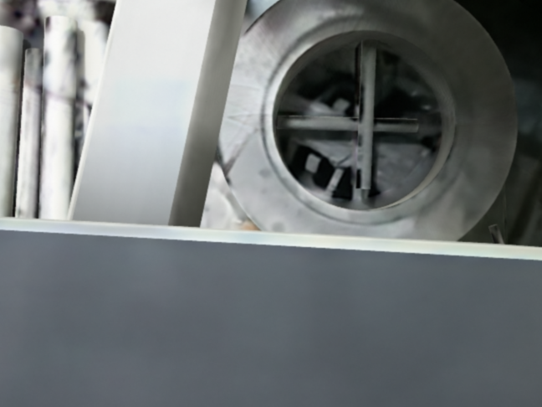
extra camera distance the surface at (493, 127) compared to the surface at (310, 404):
27 inches
depth to the surface at (252, 384):
4 inches
the surface at (212, 213) distance from lens:
38 inches
the surface at (150, 358) range from camera:
4 inches
viewer distance to the surface at (309, 214):
32 inches
estimated depth of the surface at (493, 251):
4 inches
